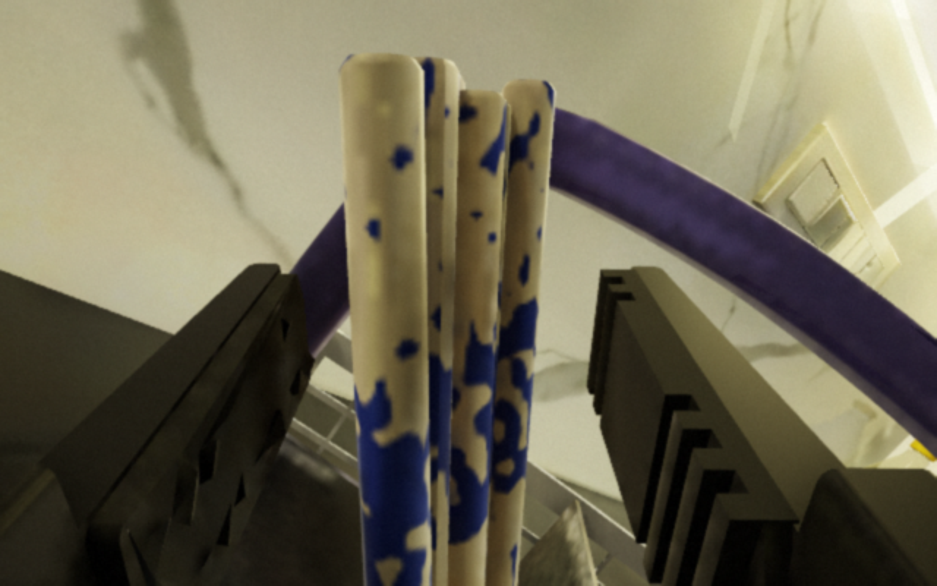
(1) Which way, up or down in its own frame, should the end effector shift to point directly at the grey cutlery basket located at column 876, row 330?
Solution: down
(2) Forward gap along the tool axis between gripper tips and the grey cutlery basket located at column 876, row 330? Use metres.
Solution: 0.027 m
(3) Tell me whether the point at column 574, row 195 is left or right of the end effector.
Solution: right
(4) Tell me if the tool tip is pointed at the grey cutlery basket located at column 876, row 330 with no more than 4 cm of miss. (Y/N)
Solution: N
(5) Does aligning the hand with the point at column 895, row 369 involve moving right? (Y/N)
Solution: Y
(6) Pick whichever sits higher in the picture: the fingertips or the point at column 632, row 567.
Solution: the fingertips
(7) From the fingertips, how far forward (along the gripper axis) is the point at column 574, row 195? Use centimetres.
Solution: 4.0 cm
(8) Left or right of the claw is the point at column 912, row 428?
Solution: right
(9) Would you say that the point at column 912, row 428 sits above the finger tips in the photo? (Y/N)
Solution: N
